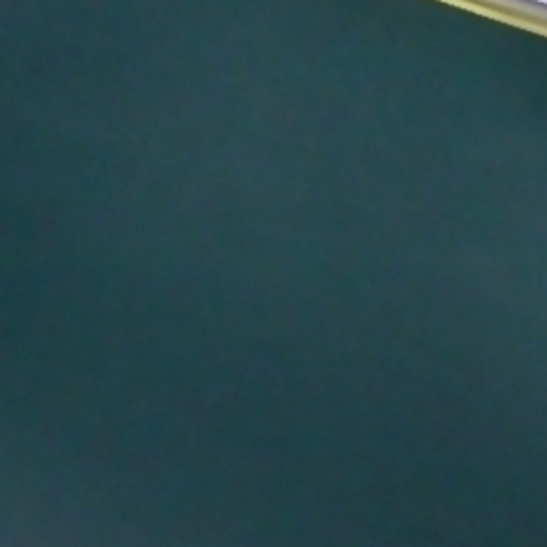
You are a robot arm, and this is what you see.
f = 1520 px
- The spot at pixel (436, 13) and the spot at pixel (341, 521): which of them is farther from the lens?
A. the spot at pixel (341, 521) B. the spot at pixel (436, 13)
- B
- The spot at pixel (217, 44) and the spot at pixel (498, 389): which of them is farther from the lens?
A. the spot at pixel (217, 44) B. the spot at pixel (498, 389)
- A
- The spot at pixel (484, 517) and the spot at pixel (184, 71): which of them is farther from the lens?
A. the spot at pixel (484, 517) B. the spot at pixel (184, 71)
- B
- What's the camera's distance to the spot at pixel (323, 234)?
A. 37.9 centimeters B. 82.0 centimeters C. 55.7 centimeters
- A
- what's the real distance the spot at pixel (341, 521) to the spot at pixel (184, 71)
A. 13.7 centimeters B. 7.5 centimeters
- A
